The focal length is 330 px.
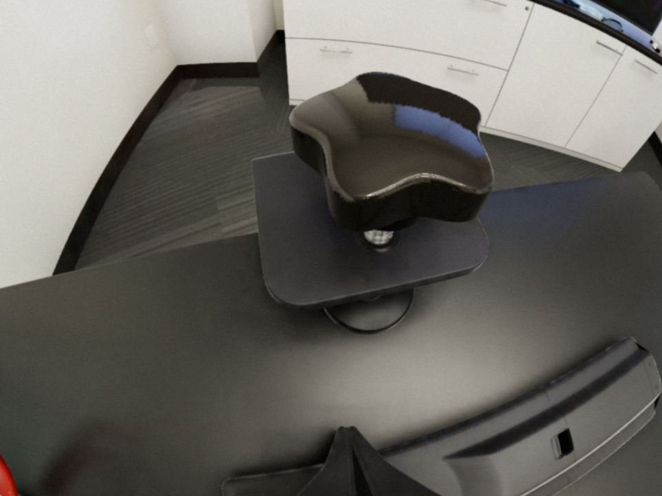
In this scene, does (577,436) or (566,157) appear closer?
(577,436)

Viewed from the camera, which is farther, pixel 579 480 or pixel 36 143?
pixel 36 143

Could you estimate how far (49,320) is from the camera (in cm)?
13.5

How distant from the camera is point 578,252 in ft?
0.509

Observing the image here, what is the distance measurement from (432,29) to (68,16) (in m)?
1.337

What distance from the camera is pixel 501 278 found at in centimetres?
14.9

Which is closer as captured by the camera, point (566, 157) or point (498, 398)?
point (498, 398)

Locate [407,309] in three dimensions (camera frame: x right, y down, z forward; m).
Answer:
(0.033, 0.026, 0.137)

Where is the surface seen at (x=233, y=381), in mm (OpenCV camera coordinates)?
(-40, 56, 127)

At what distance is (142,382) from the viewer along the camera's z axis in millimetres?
124

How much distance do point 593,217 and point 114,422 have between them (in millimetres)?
289

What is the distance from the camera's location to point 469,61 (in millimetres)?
1102

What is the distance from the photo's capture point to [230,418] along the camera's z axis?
0.390 ft

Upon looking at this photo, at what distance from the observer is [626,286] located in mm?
144

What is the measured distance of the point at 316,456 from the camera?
0.112 meters

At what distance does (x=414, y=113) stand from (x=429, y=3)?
4.089ft

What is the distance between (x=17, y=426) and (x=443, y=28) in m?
1.410
